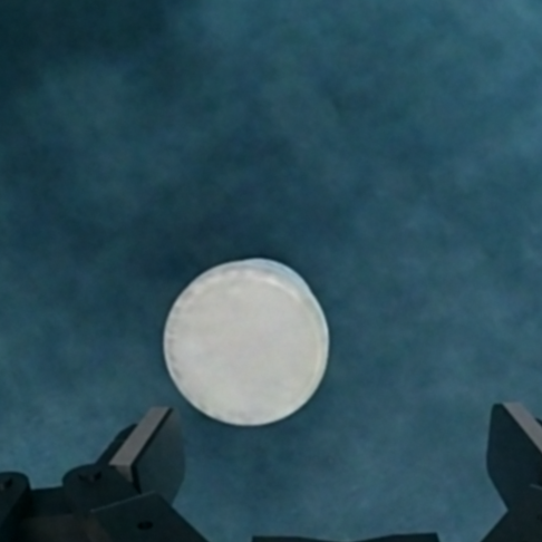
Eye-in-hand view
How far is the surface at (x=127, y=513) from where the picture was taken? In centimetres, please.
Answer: 7.9 centimetres
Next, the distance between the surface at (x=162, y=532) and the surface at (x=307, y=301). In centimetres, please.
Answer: 10.6 centimetres
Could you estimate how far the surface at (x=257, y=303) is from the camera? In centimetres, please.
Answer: 17.3 centimetres
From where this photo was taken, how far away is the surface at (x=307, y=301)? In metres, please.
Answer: 0.172 metres
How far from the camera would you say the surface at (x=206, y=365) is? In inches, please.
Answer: 7.0 inches
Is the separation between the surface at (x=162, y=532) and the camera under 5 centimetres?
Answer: nope
